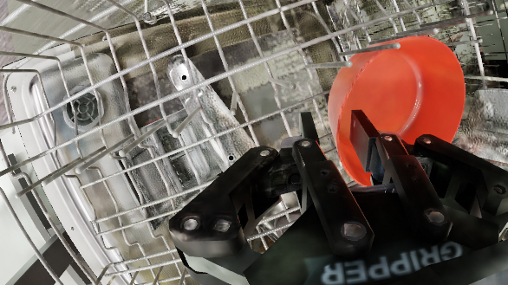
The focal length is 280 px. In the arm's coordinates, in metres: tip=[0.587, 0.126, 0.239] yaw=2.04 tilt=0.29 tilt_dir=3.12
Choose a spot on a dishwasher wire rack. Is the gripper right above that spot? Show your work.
Dishwasher wire rack: at (498, 120)
Spot straight below the gripper: (269, 93)
Error right in the picture: about 0.183 m
Error up in the picture: about -0.014 m
Picture right, in the arm's axes = (cos(yaw), sin(yaw)) = (cos(2.04), sin(2.04)) = (-0.452, 0.892)
Picture up, in the arm's axes = (-sin(yaw), cos(yaw)) = (-0.892, -0.452)
Move = error right * picture right + error up * picture up = 0.183 * (-0.452, 0.892) + (-0.014) * (-0.892, -0.452) = (-0.070, 0.170) m
Goal = tip + move = (0.587, 0.126) + (-0.070, 0.170) = (0.517, 0.296) m
Distance to move = sqrt((-0.070)^2 + 0.170^2) = 0.184 m
Lined up (within 0.02 m)? 0.184 >= 0.02, so no
